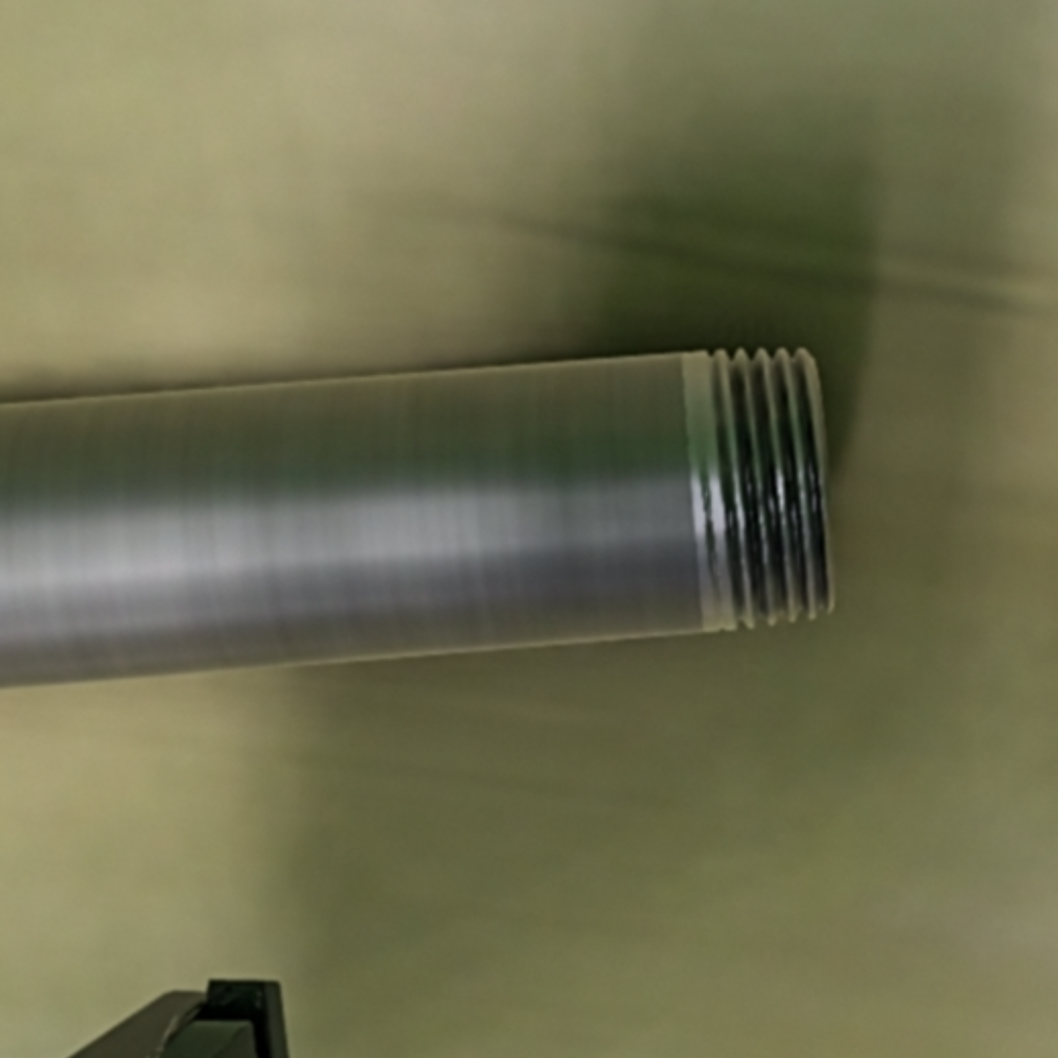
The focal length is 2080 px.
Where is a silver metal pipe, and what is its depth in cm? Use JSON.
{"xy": [204, 547], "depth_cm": 21.9}
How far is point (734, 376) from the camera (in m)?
0.231
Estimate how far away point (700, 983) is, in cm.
27.0
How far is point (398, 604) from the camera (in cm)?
22.3
